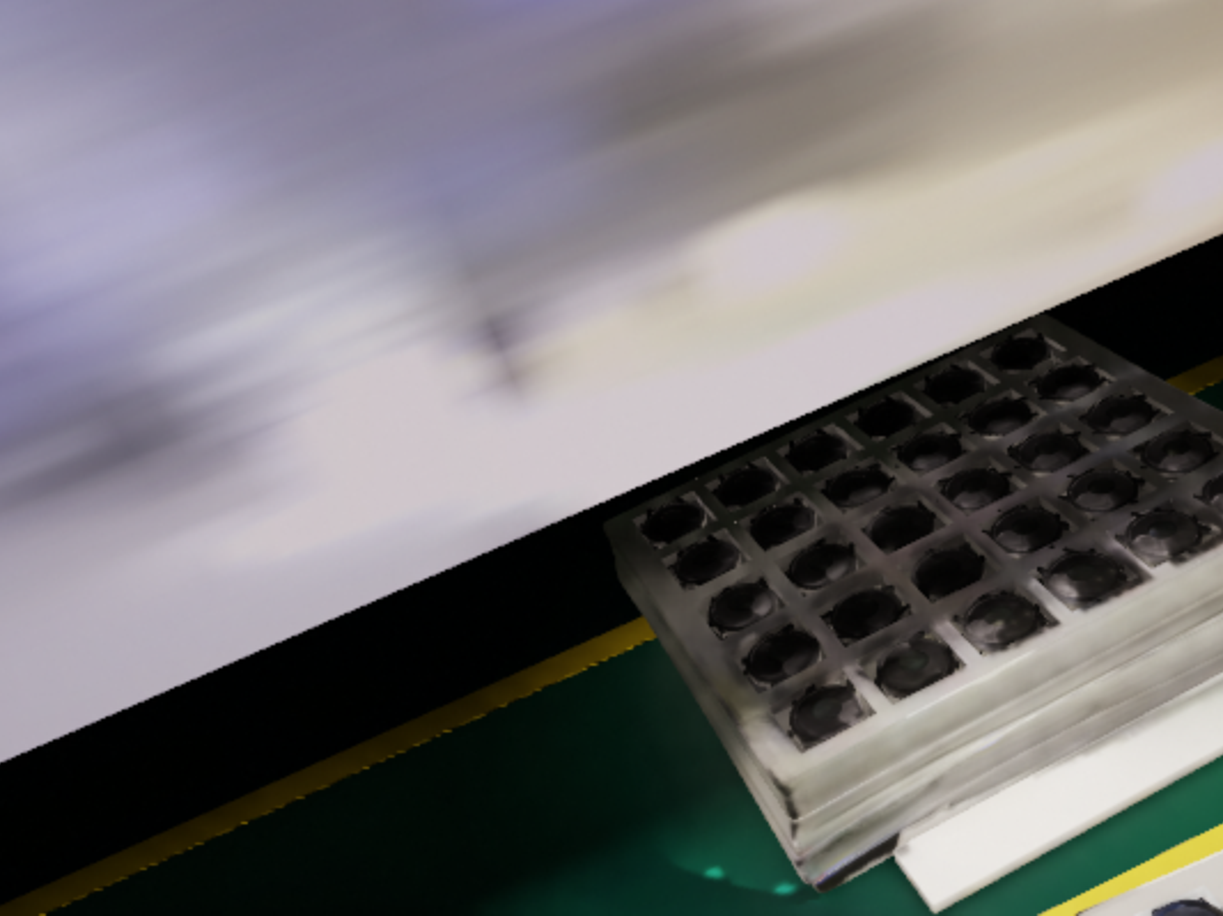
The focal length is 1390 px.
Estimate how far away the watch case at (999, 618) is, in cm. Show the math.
Physical span ≈ 5.1 cm
Edge pixels: (964, 637), (1031, 601)
Span in the image = √((1031 - 964)² + (637 - 601)²) = 76 px
Distance = focal length · physical span / span in the image = 1390 · 5.1 / 76 = 93.3 cm
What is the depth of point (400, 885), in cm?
99.3
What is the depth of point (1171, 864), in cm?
84.6
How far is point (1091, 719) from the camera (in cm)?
92.6
